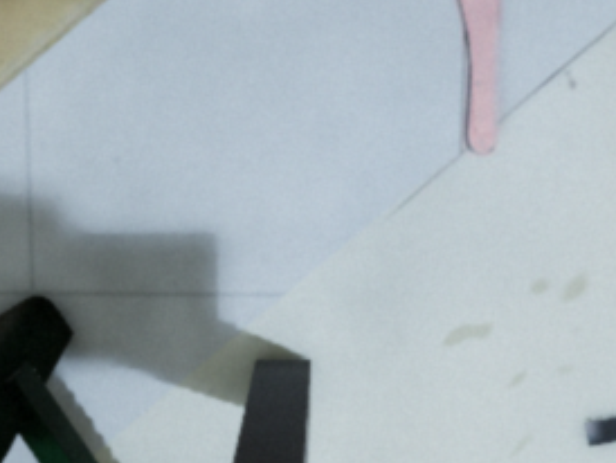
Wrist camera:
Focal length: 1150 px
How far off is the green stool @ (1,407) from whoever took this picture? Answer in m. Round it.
0.94
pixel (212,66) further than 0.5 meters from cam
yes
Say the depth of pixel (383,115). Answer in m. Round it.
1.05
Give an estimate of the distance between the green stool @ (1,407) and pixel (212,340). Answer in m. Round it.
0.23
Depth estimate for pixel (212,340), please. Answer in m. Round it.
1.10
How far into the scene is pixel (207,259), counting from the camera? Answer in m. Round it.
1.08
